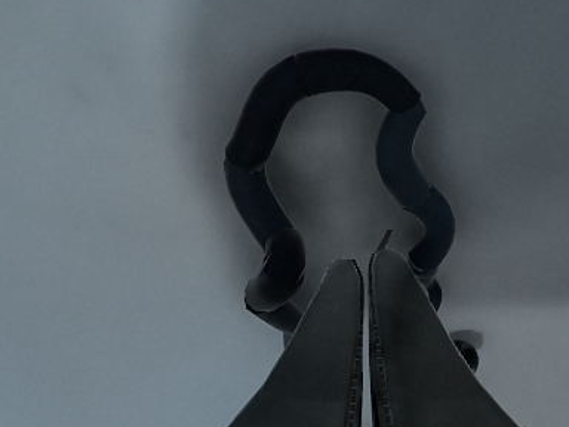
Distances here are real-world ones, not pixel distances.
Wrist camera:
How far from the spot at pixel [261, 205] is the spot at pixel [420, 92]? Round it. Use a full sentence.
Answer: The distance of the spot at pixel [420, 92] from the spot at pixel [261, 205] is about 3 cm.
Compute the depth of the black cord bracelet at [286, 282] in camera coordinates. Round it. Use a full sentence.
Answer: The black cord bracelet at [286, 282] is at a depth of 8 cm.
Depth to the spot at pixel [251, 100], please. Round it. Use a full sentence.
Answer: The spot at pixel [251, 100] has a depth from the camera of 7 cm.
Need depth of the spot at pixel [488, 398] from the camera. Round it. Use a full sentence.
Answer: The spot at pixel [488, 398] appears at a camera distance of 4 cm.
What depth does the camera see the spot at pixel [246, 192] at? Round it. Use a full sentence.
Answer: The spot at pixel [246, 192] lies at roughly 8 cm from the camera.
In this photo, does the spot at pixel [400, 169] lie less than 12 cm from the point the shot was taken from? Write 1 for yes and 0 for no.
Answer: 1
